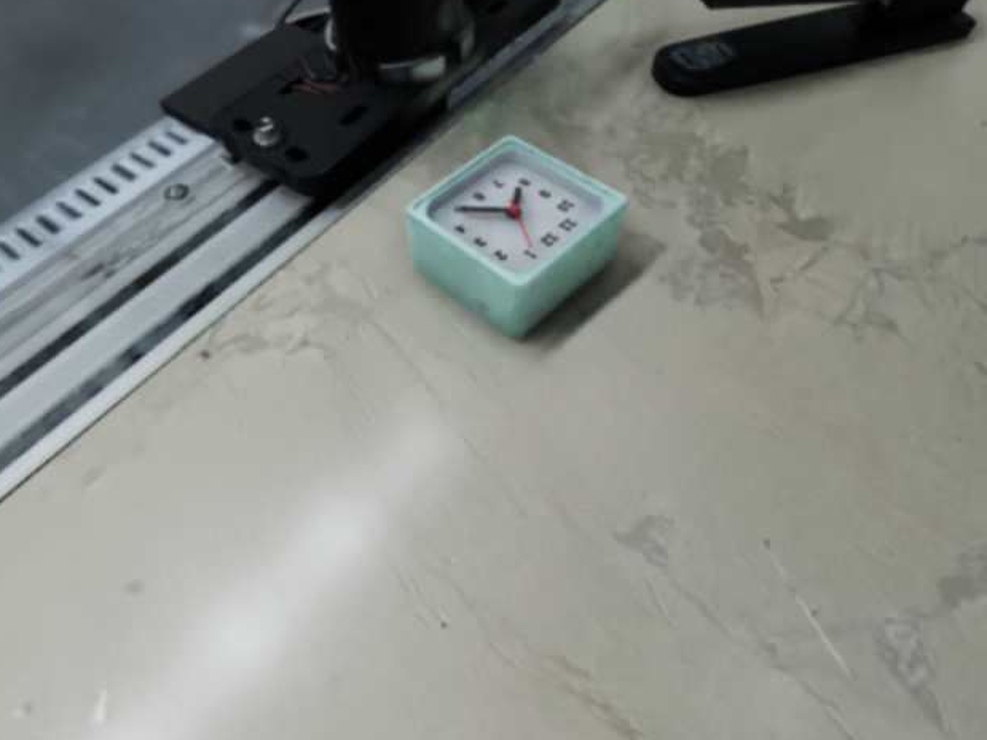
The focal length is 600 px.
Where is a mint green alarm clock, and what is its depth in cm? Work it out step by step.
Pixel: (520, 246)
Opposite edges: (445, 178), (586, 281)
Apparent size = sqrt((586 - 445)**2 + (281 - 178)**2) = 175 px
True size ~ 6.6 cm
Distance from the camera = focal length * true size / apparent size = 600 * 6.6 / 175 = 22.6 cm
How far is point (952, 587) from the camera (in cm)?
17.0
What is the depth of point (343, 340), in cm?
23.2
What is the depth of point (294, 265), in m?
0.255
